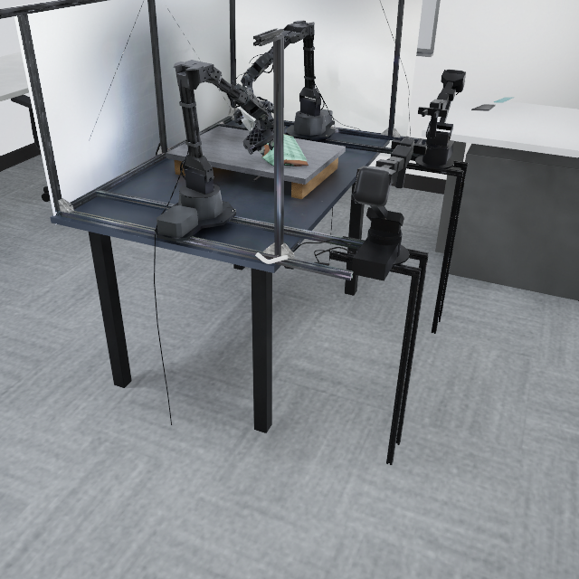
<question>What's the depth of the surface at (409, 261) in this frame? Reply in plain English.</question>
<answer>The distance between the lens and the surface at (409, 261) is 3.30 m.</answer>
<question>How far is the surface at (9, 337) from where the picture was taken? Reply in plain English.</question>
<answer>Seen from the camera, the surface at (9, 337) lies at a depth of 2.66 m.</answer>
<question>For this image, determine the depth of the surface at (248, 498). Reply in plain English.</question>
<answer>From where the picture was taken, the surface at (248, 498) is about 1.95 m away.</answer>
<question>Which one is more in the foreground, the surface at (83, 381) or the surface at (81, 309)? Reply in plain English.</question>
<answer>For the surface at (83, 381) versus the surface at (81, 309), closer to the camera is the surface at (83, 381).</answer>
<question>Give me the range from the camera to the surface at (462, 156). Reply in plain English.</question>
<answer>The range from the camera to the surface at (462, 156) is 3.12 m.</answer>
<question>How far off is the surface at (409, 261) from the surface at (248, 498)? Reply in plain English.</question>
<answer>Straight-line distance, the surface at (248, 498) to the surface at (409, 261): 1.74 m.</answer>
